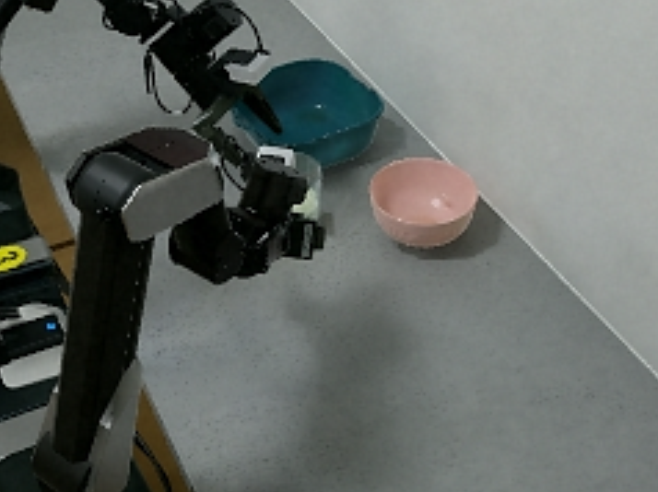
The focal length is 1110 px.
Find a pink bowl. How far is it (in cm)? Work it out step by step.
Pixel: (407, 197)
Endpoints: (371, 201), (475, 201)
Size in pixels = 475 - 371 = 104 px
True size ≈ 14.5 cm
Depth = focal length × true size / size in pixels = 1110 × 14.5 / 104 = 154.8 cm
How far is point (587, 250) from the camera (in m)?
1.409
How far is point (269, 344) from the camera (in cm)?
139.7
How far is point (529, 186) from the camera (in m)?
1.499
